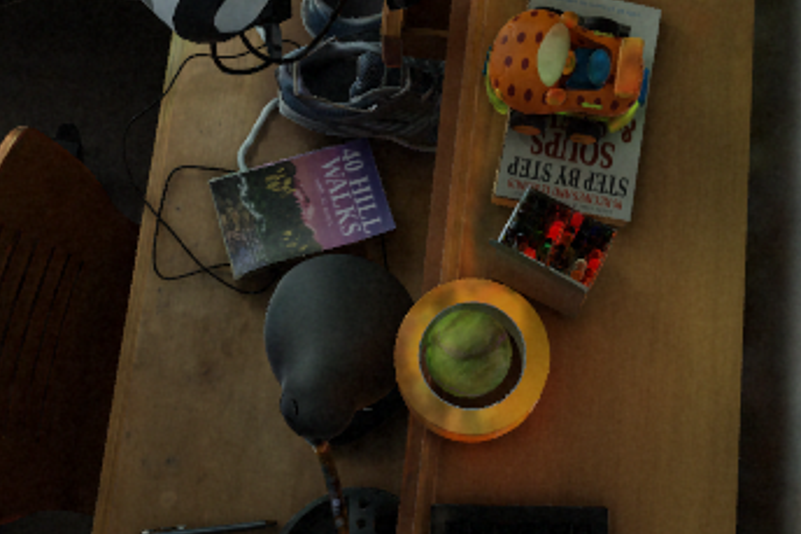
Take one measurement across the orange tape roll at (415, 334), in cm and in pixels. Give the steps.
Physical size ≈ 11.6 cm
Edges: (471, 280), (471, 443)
Apparent size = 443 - 280 = 163 px
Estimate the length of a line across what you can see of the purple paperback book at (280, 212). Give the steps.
Physical size ≈ 16.8 cm
Edges: (221, 230), (381, 182)
Apparent size = sqrt((381 - 221)^2 + (230 - 182)^2) = 167 px
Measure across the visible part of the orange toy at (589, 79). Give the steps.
Physical size ≈ 12.7 cm
Edges: (484, 62), (647, 89)
Apparent size = sqrt((647 - 484)^2 + (89 - 62)^2) = 165 px
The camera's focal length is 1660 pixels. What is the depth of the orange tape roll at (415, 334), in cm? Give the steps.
Distance = focal length * physical size / apparent size = 1660 * 11.6 / 163 = 118.1 cm
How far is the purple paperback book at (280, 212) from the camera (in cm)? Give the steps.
Distance = focal length * physical size / apparent size = 1660 * 16.8 / 167 = 167.0 cm
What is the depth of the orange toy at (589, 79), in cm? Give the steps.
Distance = focal length * physical size / apparent size = 1660 * 12.7 / 165 = 127.8 cm
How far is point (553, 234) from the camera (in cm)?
118.4
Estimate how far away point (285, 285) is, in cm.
133.7
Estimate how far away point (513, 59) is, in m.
1.250
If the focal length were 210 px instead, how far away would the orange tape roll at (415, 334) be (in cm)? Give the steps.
Distance = focal length * physical size / apparent size = 210 * 11.6 / 163 = 14.9 cm
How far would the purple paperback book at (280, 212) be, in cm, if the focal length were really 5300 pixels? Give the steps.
Distance = focal length * physical size / apparent size = 5300 * 16.8 / 167 = 533.2 cm
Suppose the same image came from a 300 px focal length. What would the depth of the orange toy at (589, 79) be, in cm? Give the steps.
Distance = focal length * physical size / apparent size = 300 * 12.7 / 165 = 23.1 cm
